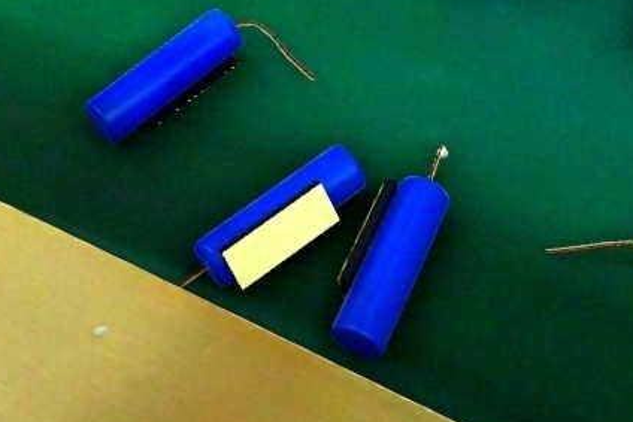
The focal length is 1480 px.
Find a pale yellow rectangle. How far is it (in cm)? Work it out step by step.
Pixel: (275, 231)
Edges: (232, 271), (330, 201)
Size in pixels = sqrt((330 - 232)^2 + (271 - 201)^2) = 120 px
True size ≈ 4.4 cm
Distance from the camera = focal length * true size / size in pixels = 1480 * 4.4 / 120 = 54.3 cm
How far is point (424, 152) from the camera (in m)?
0.564
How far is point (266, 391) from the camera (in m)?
0.493
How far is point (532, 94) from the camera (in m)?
0.573
